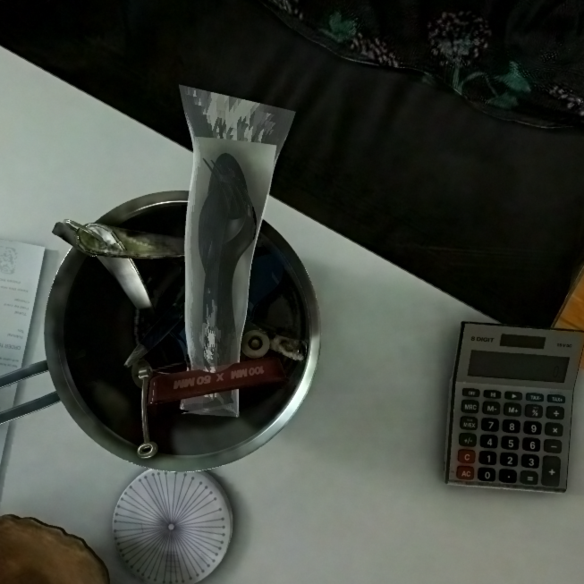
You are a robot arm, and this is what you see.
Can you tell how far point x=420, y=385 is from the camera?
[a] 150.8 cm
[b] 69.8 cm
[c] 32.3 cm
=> [c] 32.3 cm
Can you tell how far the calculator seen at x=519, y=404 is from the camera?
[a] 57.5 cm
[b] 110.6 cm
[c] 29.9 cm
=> [c] 29.9 cm
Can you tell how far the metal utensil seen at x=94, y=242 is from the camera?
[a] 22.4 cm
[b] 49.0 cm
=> [a] 22.4 cm
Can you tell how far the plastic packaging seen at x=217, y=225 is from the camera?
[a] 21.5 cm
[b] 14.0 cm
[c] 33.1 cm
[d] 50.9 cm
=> [a] 21.5 cm
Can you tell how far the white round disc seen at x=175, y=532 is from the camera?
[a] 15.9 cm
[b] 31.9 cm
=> [b] 31.9 cm
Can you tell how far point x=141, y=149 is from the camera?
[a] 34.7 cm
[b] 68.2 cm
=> [a] 34.7 cm
